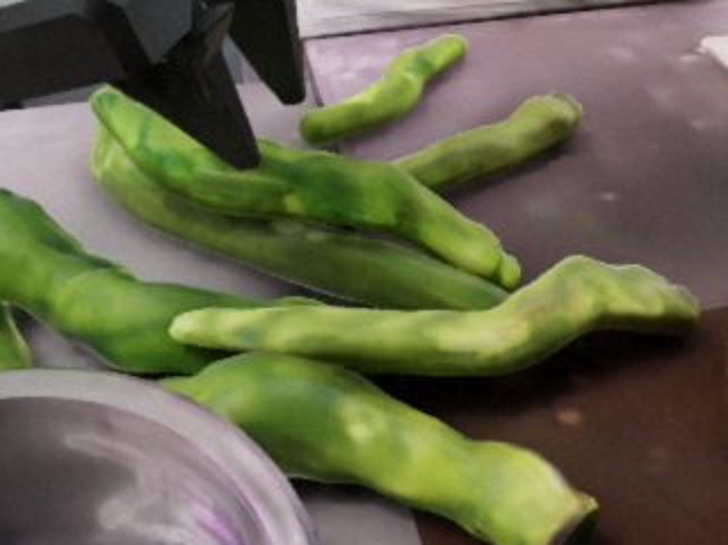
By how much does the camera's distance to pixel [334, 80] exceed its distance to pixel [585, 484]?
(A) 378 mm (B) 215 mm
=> B
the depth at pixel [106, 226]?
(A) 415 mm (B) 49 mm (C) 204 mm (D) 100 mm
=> A
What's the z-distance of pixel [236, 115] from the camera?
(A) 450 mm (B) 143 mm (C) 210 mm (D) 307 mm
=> D
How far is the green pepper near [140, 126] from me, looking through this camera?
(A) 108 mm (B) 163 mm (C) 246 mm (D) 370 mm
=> D
